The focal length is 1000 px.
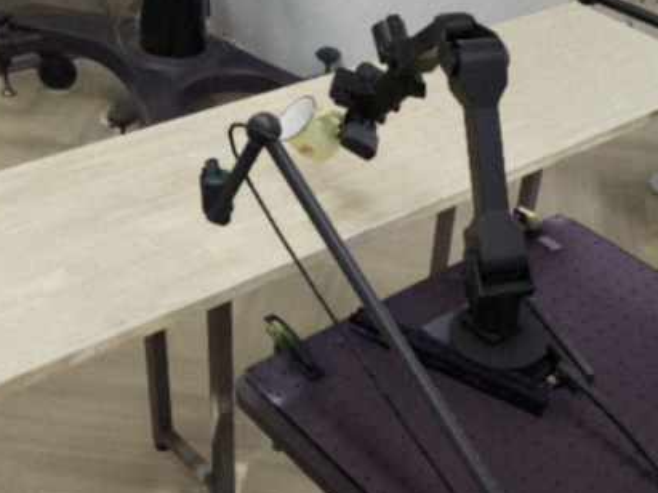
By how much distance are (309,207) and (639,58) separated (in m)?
1.529

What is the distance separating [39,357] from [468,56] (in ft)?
2.435

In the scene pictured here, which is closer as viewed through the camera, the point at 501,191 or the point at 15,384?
the point at 501,191

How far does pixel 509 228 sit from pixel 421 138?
728 millimetres

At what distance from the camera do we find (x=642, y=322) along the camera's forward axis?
1.459 meters

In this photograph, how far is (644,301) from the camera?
1.500 meters

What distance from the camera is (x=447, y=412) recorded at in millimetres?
1066

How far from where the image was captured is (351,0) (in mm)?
3104

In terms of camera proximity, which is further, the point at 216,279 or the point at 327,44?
the point at 327,44

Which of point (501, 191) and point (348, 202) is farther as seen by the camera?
point (348, 202)

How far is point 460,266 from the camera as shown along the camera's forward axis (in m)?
1.558

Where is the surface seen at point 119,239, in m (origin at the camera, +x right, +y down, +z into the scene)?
(-0.348, -0.012, 1.702)

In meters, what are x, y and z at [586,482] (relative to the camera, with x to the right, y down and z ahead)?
(0.318, 0.291, 1.207)

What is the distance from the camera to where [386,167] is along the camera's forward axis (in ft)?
6.304

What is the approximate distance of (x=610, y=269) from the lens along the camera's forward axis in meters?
1.564

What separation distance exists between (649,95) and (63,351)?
142.6 centimetres

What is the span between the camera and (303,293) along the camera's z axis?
8.835 feet
